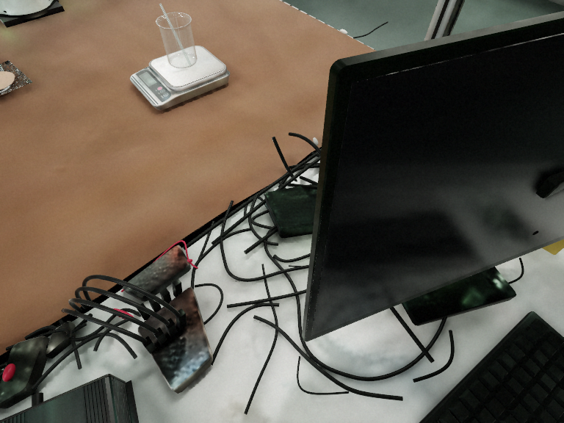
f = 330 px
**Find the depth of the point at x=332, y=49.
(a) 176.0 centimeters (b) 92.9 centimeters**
b

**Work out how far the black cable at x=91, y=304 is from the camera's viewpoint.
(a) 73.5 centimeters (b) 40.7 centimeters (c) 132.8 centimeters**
b

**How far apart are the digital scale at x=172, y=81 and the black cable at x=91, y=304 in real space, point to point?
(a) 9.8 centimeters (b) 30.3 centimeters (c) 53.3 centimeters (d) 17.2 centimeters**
c

